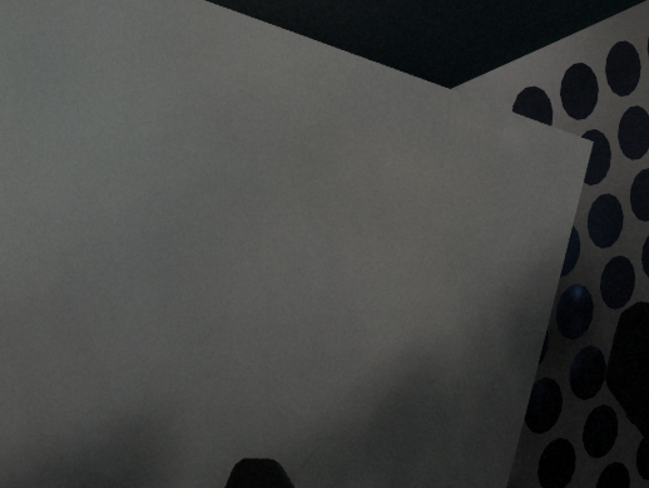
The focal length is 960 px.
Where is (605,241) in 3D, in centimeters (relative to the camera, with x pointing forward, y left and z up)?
(18.0, -5.1, 0.1)

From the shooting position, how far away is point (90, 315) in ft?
0.392

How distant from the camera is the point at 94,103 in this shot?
11.7 centimetres

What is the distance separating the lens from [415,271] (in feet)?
0.498

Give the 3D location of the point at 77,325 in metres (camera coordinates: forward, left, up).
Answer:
(0.118, 0.031, -0.010)

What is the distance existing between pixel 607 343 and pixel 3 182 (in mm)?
118

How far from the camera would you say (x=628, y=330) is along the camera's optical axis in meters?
0.131

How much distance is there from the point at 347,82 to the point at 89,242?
46 mm

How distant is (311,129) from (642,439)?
9.9cm

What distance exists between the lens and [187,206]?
0.126 m

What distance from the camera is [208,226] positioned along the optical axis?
0.422 ft

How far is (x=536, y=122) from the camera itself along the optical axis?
0.165 m

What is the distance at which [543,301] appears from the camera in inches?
6.68

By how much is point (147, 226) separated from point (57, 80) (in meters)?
0.022

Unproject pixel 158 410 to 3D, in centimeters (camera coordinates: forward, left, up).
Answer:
(12.7, 2.2, -2.2)

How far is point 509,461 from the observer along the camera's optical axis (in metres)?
0.168

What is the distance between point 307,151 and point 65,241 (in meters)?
0.039
